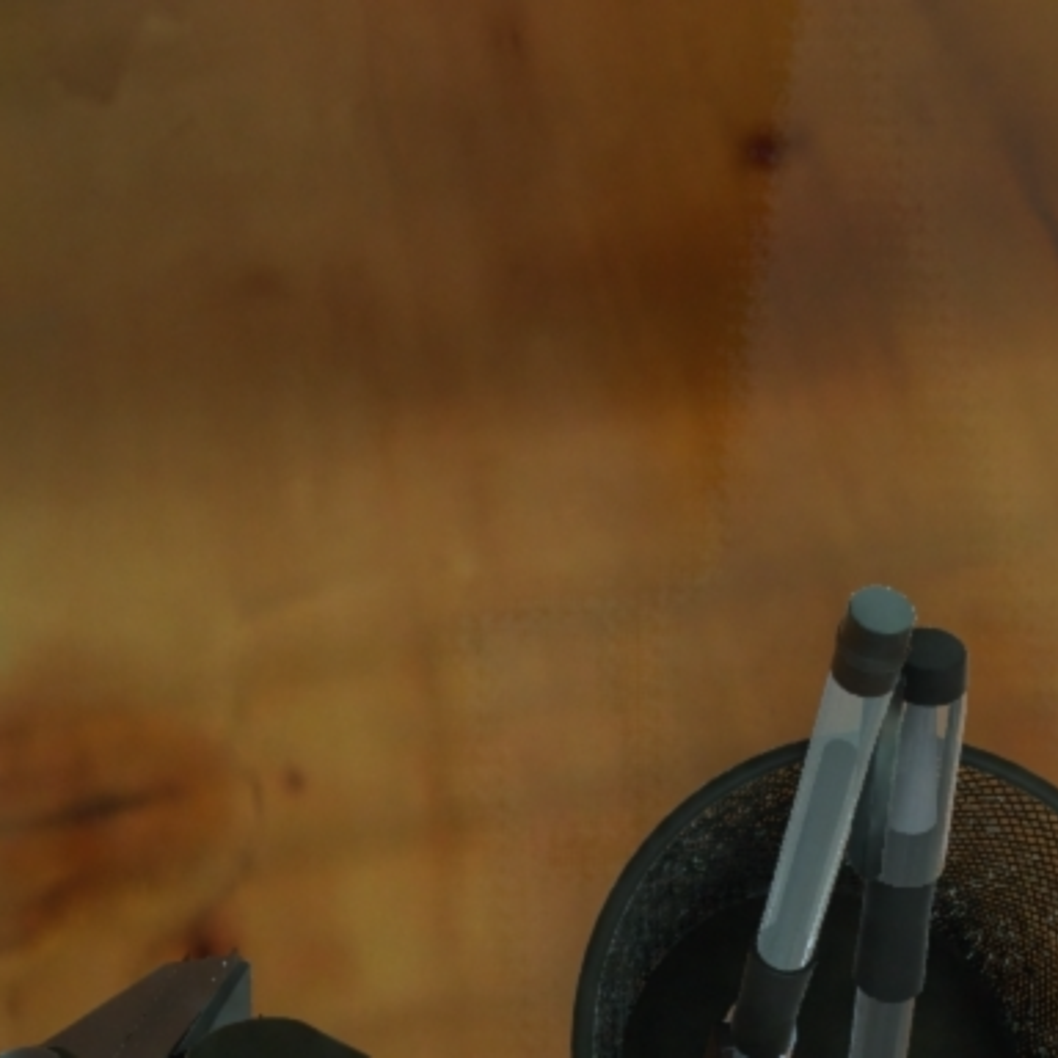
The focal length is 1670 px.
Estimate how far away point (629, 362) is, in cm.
39.4
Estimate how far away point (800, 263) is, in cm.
40.5
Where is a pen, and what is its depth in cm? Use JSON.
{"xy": [896, 770], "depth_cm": 24.3}
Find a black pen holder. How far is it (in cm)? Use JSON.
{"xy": [954, 1020], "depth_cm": 33.8}
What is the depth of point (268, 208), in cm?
40.7
